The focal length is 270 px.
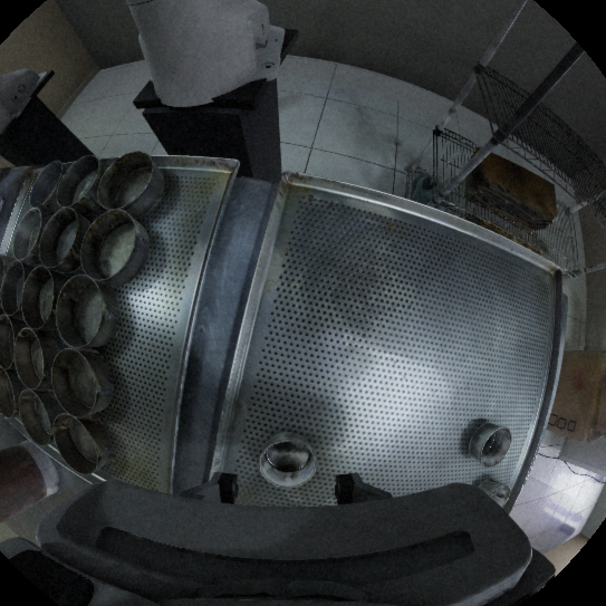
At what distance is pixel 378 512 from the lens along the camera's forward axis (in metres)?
0.089

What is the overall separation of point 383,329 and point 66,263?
0.981ft

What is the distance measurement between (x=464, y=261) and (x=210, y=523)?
27.2 centimetres

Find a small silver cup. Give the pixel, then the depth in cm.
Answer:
[285,451], 19.2 cm

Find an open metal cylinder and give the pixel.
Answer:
[69, 439]

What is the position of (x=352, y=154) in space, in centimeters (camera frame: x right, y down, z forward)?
(26.7, -77.8, 123.1)

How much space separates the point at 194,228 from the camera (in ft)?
0.694

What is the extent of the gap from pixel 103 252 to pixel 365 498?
0.293m

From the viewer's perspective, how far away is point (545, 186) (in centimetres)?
69.7

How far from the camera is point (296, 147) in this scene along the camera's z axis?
122.1 cm

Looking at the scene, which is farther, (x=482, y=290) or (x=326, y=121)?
(x=326, y=121)

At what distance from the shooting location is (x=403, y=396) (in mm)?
203

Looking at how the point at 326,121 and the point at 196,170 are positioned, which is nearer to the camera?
the point at 196,170

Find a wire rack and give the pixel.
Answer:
(424, 194)

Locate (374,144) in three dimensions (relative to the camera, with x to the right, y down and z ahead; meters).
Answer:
(0.404, -0.869, 1.247)

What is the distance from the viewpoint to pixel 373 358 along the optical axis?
0.674 feet

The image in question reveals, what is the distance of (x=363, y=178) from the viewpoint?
3.986 feet

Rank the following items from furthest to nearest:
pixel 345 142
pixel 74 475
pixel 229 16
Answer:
pixel 345 142, pixel 74 475, pixel 229 16

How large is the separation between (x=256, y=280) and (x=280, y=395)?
92mm

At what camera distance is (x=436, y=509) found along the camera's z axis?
3.28 inches
